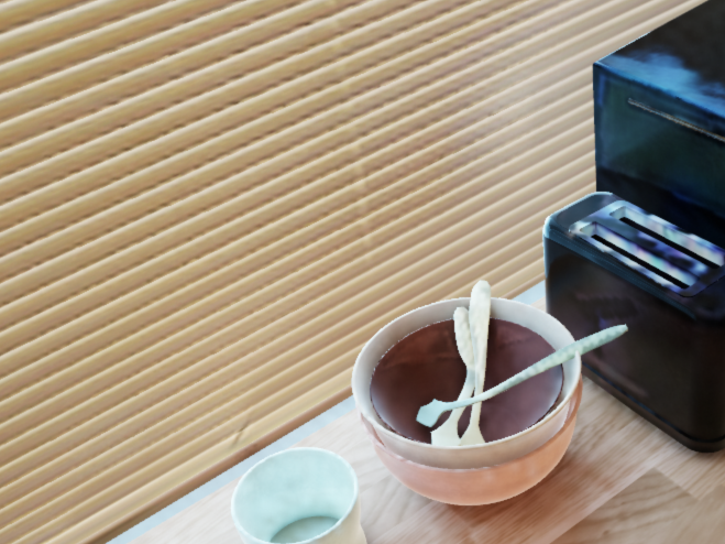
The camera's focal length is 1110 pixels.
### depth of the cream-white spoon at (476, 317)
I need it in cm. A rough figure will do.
99

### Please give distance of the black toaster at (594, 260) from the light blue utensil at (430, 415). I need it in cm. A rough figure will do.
20

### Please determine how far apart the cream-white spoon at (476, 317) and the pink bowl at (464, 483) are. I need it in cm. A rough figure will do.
17

